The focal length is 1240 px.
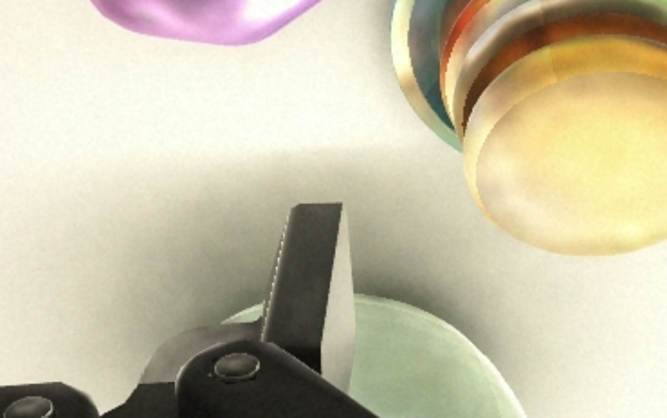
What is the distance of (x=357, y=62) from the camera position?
35.1 centimetres

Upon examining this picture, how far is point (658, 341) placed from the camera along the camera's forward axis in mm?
425

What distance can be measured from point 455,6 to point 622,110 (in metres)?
0.06

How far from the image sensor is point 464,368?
1.223 ft

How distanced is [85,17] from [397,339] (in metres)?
0.13

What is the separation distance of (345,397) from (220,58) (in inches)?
9.83

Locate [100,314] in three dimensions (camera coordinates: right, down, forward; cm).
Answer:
(-7.8, 3.6, 42.6)

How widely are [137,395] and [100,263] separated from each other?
29.1 centimetres

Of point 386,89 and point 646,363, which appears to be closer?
point 386,89

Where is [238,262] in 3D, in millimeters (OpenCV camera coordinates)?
(-30, 17, 407)

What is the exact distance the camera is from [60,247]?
40.6 cm

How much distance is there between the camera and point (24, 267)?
412mm

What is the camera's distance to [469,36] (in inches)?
11.81

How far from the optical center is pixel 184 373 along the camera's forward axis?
0.12 metres

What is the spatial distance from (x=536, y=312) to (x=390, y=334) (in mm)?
69

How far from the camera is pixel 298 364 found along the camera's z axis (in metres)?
0.12

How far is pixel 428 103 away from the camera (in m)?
0.34

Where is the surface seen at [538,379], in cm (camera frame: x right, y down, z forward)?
(7.4, 6.2, 44.2)

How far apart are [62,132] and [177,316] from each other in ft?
0.27
